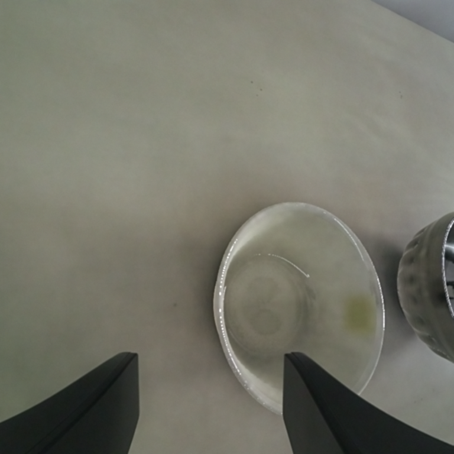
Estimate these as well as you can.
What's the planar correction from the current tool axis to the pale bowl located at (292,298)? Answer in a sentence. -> In the tool frame, pointing the fingers straight at the pale bowl located at (292,298) calls for a shift of 55 mm to the right and 29 mm down.
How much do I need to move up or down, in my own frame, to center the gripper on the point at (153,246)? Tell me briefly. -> About 17 mm up.
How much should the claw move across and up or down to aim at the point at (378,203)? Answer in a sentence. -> Adjust 158 mm to the right and 38 mm up.
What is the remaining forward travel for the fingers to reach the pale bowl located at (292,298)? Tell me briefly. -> Roughly 153 mm ahead of the tips.
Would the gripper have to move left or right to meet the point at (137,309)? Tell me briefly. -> Left!
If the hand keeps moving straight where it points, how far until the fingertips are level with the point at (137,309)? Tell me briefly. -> 107 mm or so.
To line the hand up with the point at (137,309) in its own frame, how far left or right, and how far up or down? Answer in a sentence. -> Aligning the claw with the point at (137,309) in the tool frame takes 52 mm to the left and 19 mm down.
